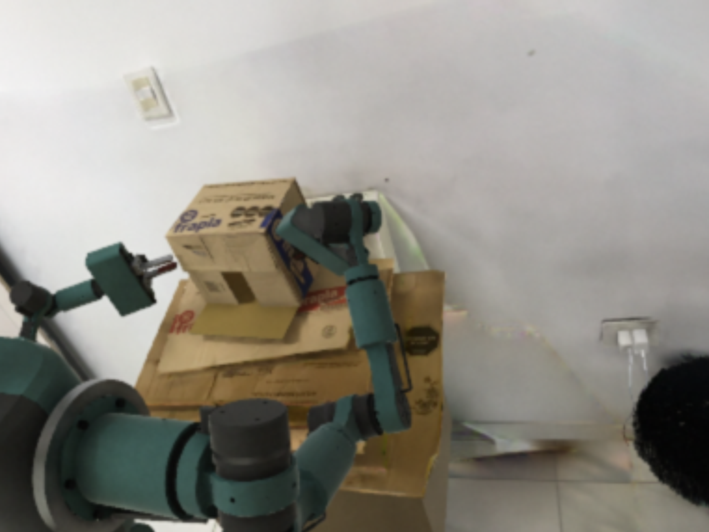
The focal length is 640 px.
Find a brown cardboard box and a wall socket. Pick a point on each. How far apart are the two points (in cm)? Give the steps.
Brown cardboard box: at (257, 274), depth ~ 124.5 cm
Wall socket: at (609, 326), depth ~ 153.6 cm
Gap across the image ~ 84.0 cm
Depth gap = 153.6 - 124.5 = 29.1 cm
Distance = sqrt(gap across the image**2 + depth gap**2) = sqrt(84.0**2 + 29.1**2) = 88.9 cm
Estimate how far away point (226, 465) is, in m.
0.571
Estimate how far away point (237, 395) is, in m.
1.211
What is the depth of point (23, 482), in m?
0.645
